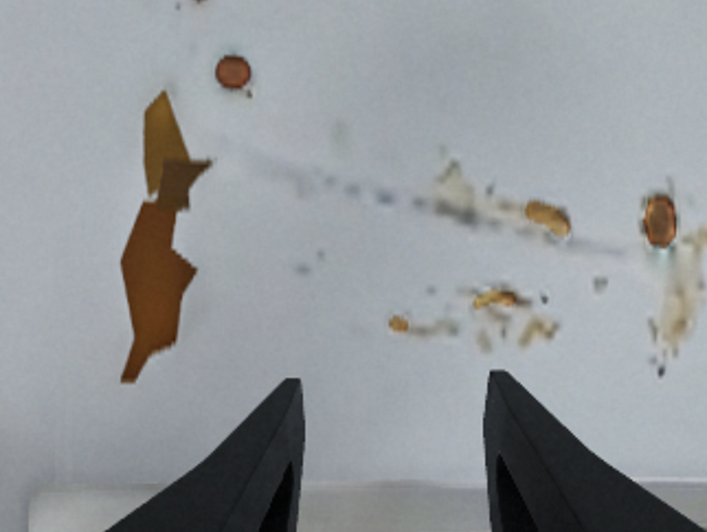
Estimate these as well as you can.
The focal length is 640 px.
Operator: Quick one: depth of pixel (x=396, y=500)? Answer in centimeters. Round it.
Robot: 27cm
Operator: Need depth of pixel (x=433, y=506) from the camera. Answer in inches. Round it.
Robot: 11in
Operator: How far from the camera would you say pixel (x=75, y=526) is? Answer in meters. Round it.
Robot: 0.26m
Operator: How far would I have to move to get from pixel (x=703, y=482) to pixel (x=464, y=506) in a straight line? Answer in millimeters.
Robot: 117mm
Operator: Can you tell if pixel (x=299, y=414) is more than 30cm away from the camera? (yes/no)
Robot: no
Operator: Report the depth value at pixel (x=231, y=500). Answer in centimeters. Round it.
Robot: 7cm
